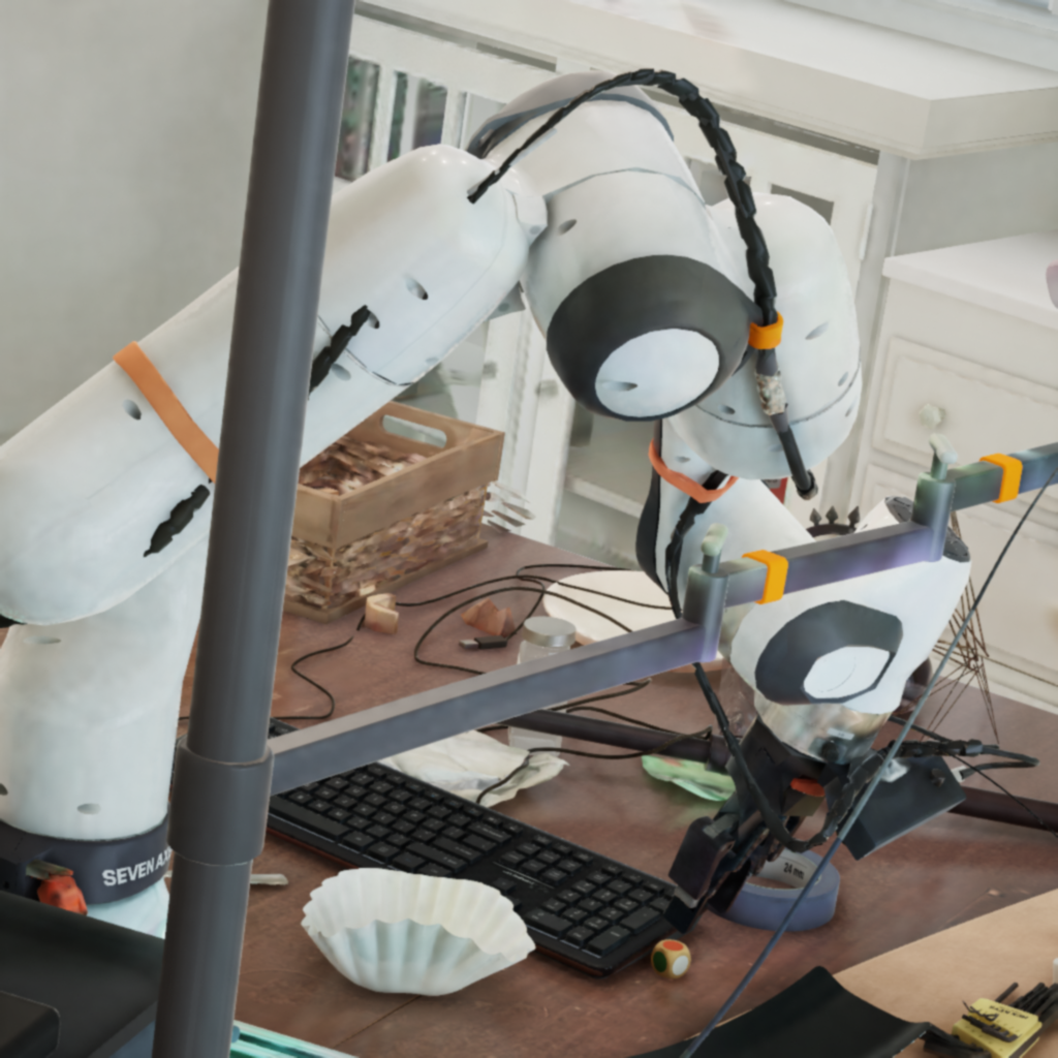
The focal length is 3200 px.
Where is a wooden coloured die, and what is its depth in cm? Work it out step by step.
Pixel: (665, 952)
Endpoints: (650, 958), (691, 958)
Apparent size = 691 - 650 = 41 px
Real size ≈ 2.9 cm
Depth = focal length * real size / apparent size = 3200 * 2.9 / 41 = 226.3 cm
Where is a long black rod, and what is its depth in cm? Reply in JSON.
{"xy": [642, 741], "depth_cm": 258.9}
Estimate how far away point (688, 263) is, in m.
1.707
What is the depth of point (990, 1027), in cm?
222.6
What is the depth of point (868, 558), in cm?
172.5
